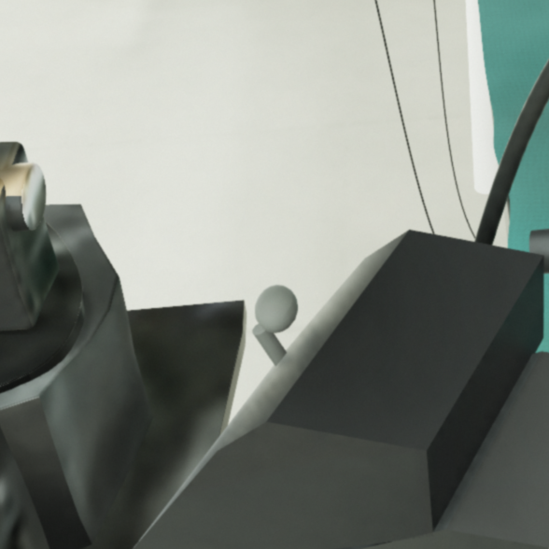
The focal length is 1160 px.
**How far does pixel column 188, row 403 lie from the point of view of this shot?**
41.6 centimetres

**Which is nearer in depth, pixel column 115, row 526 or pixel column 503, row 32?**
pixel column 115, row 526

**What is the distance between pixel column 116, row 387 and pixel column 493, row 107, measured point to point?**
28.9 centimetres

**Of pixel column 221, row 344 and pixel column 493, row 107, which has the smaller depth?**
pixel column 221, row 344

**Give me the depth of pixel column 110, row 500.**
38.4 centimetres

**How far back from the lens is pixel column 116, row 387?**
37.8 centimetres

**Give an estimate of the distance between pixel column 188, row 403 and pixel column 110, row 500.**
4.8 centimetres

